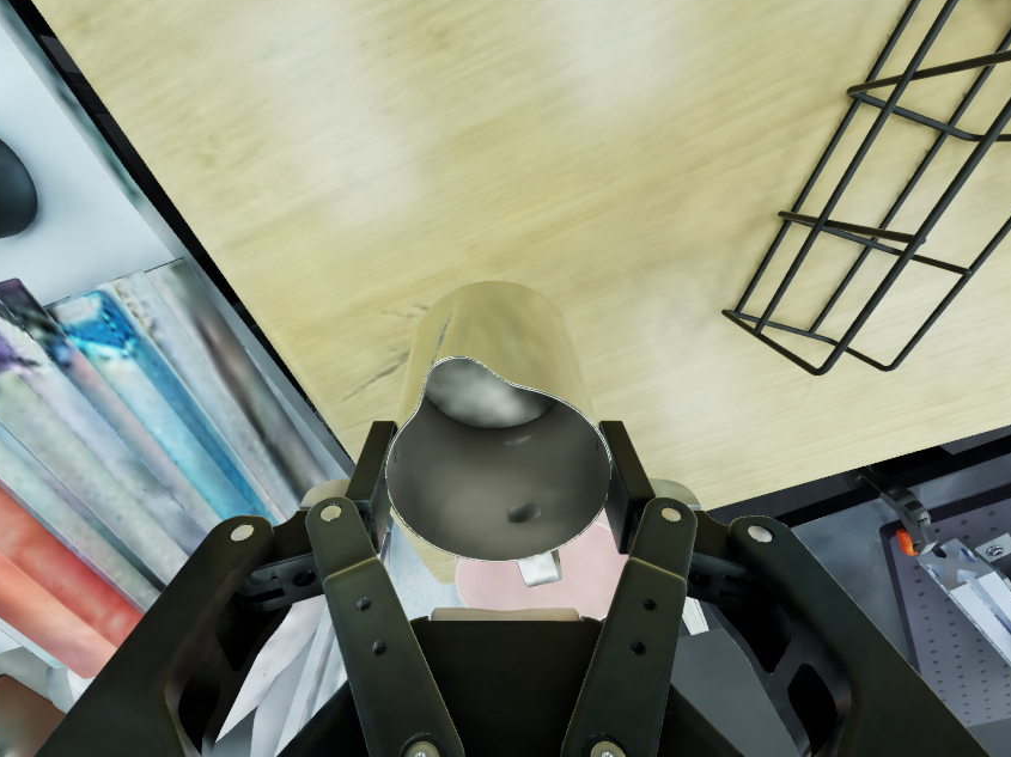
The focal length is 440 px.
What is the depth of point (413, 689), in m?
0.068
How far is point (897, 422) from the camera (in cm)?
35.2
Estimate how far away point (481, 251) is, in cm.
28.9
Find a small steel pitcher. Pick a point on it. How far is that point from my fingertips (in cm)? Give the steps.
Where the fingertips would meet: at (496, 434), depth ≈ 15.7 cm
Small steel pitcher: at (507, 487), depth ≈ 18.2 cm
Forward = object depth − fingertip depth = 18.2 − 15.7 = 2.5 cm
Right of the fingertips ≈ 0.6 cm
Down from the fingertips ≈ 2.5 cm
Straight-line distance = √(forward² + right² + down²) = √(2.5² + 0.6² + 2.5²) = 3.6 cm
